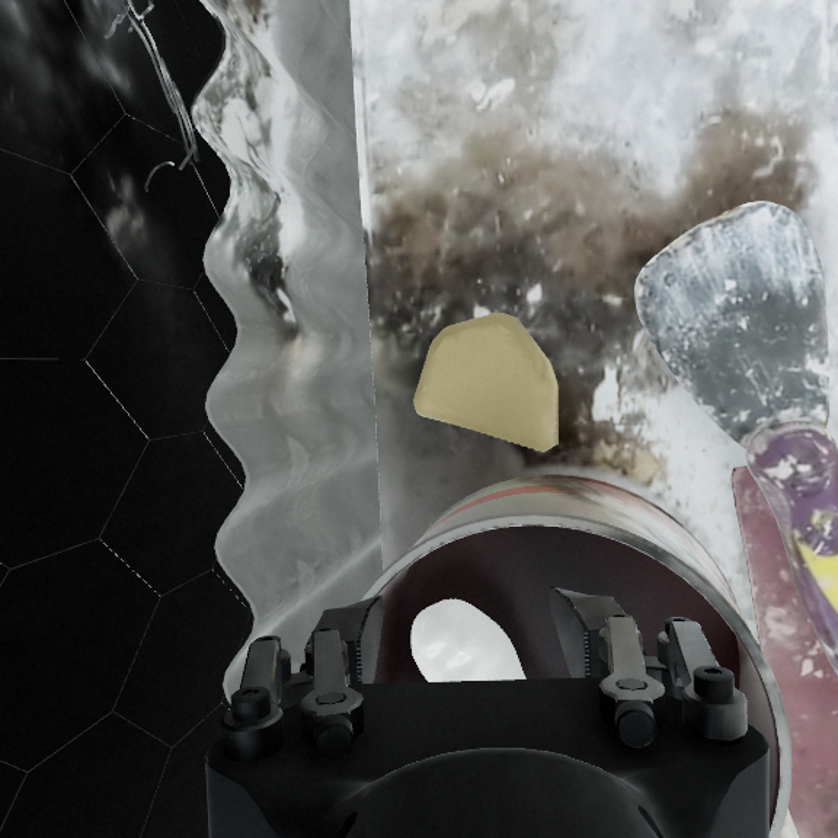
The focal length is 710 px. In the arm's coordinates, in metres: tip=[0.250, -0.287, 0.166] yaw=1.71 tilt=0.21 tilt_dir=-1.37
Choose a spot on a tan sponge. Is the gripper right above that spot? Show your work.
Tan sponge: pixel (482, 360)
Where the gripper would land: (504, 530)
Error right in the image ≈ -0.002 m
Error up in the image ≈ 0.080 m
Image right, in the arm's axes = (cos(yaw), sin(yaw)) = (cos(1.71), sin(1.71)) = (-0.139, 0.990)
Image up, in the arm's axes = (-sin(yaw), cos(yaw)) = (-0.990, -0.139)
Move = error right * image right + error up * image up = -0.002 * (-0.139, 0.990) + 0.080 * (-0.990, -0.139) = (-0.079, -0.013) m
New position = tip + move = (0.250, -0.287) + (-0.079, -0.013) = (0.171, -0.300) m
Length of the move = sqrt((-0.079)^2 + (-0.013)^2) = 0.080 m
Lined up (within 0.02 m)? 0.080 >= 0.02, so no
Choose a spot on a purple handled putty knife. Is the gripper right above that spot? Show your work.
Purple handled putty knife: pixel (758, 264)
Where the gripper would land: (504, 530)
Error right in the image ≈ 0.110 m
Error up in the image ≈ 0.114 m
Image right, in the arm's axes = (cos(yaw), sin(yaw)) = (cos(1.71), sin(1.71)) = (-0.139, 0.990)
Image up, in the arm's axes = (-sin(yaw), cos(yaw)) = (-0.990, -0.139)
Move = error right * image right + error up * image up = 0.110 * (-0.139, 0.990) + 0.114 * (-0.990, -0.139) = (-0.128, 0.093) m
New position = tip + move = (0.250, -0.287) + (-0.128, 0.093) = (0.122, -0.194) m
Length of the move = sqrt((-0.128)^2 + 0.093^2) = 0.158 m
Lined up (within 0.02 m)? 0.158 >= 0.02, so no
